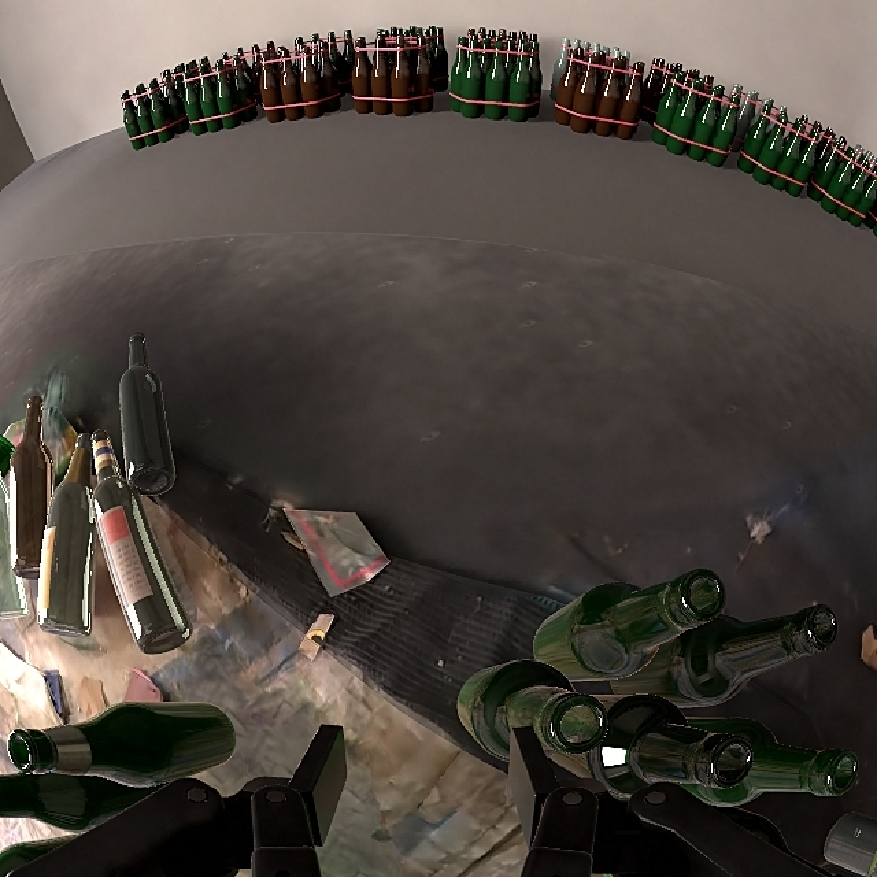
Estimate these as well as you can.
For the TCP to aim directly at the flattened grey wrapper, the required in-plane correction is 9.6 cm left and 4.0 cm up.
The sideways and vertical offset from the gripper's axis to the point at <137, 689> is 32.3 cm left and 14.3 cm down.
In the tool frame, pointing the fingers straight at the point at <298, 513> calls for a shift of 14.9 cm left and 6.1 cm up.
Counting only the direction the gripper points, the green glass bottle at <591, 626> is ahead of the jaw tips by 14.0 cm.
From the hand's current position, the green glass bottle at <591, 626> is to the right.
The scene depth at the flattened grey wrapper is 45.0 cm.
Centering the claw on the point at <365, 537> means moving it 7.3 cm left and 3.8 cm up.
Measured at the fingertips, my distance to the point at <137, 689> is 43.4 cm.
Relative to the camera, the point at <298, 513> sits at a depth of 46.1 cm.
